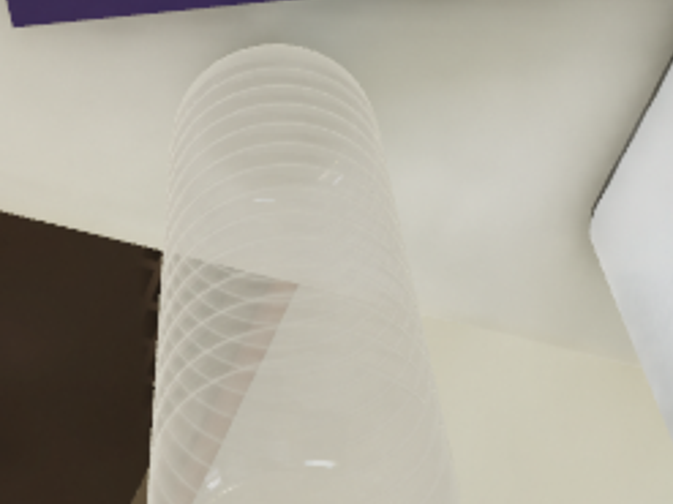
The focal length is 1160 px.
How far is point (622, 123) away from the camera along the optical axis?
0.359m

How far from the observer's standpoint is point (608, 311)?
0.403 meters

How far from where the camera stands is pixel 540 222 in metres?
0.378

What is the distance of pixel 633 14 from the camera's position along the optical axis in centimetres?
33.8

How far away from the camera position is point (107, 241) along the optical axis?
3.715ft

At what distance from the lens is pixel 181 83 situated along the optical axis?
337mm

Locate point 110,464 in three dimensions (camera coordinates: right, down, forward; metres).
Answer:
(-0.262, 0.245, 1.321)

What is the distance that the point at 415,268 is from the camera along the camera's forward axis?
38.5 centimetres

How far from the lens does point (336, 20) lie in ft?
1.082

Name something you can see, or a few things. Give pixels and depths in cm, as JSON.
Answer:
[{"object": "clear water bottle", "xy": [268, 480], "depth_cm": 20.0}]
